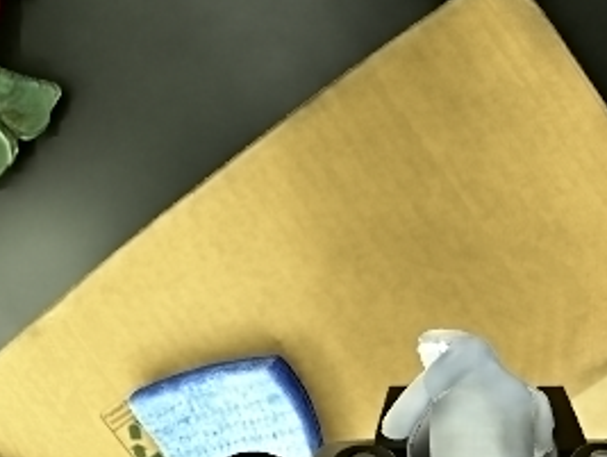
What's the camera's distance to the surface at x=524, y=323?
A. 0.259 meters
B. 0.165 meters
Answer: A
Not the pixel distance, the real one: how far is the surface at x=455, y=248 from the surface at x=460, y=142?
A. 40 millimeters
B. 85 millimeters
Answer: A
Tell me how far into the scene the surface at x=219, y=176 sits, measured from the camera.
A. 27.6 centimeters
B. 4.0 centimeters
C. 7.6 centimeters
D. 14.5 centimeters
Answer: A
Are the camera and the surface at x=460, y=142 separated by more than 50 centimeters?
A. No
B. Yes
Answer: A
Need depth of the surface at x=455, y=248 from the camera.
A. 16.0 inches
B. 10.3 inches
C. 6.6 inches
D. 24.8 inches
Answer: B
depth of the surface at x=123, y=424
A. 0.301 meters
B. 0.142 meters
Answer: A
